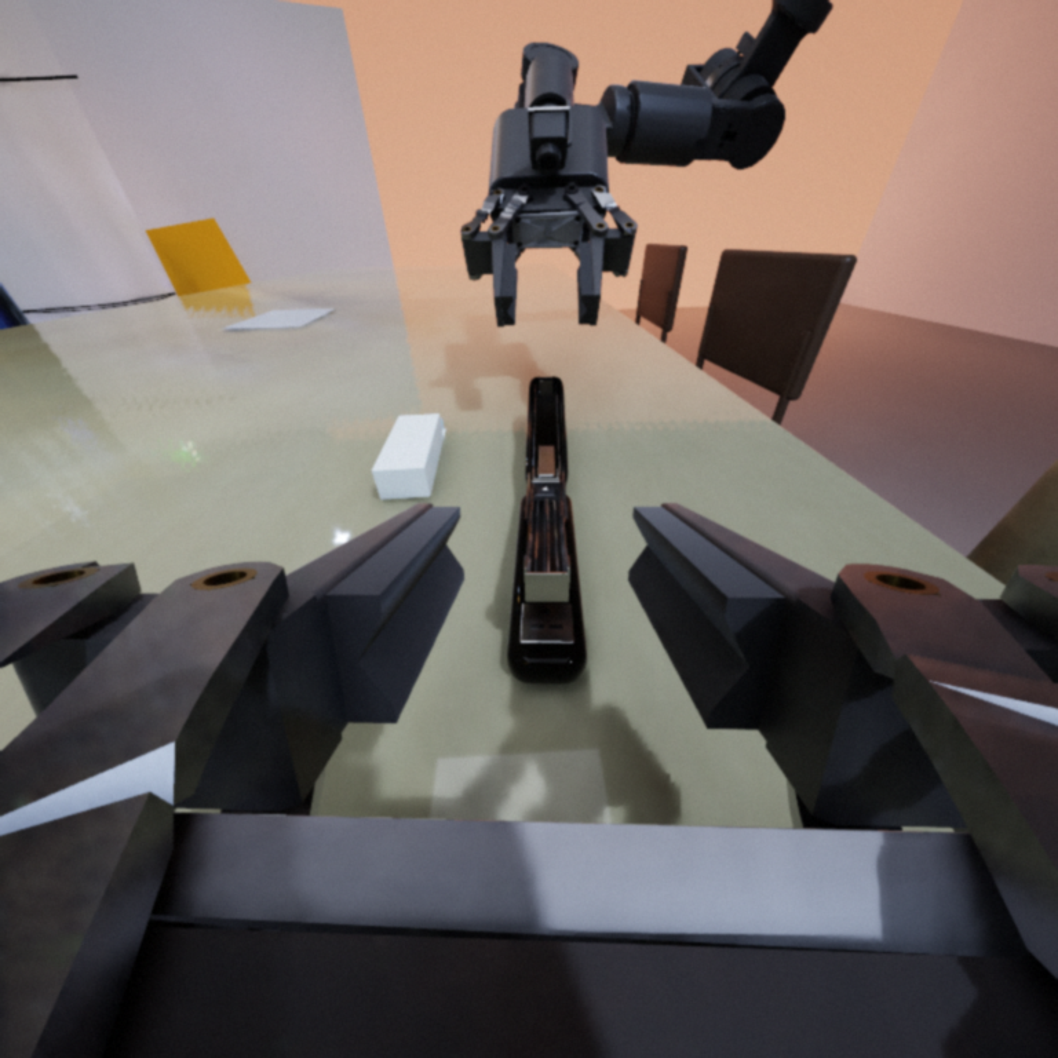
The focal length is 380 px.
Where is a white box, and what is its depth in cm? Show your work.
Location: (420, 438)
Endpoints: (381, 450), (438, 463)
Span in the image = sqrt((438 - 381)^2 + (463 - 450)^2) = 58 px
True span ≈ 3.6 cm
Depth = focal length * true span / span in the image = 380 * 3.6 / 58 = 23.6 cm
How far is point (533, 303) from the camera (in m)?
0.849
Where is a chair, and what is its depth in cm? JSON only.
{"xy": [759, 339], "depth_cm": 91.7}
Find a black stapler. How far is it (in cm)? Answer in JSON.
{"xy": [554, 568], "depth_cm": 13.9}
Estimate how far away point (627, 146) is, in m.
0.445
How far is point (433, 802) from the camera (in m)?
0.105
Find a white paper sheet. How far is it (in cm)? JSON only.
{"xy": [298, 320], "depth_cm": 72.6}
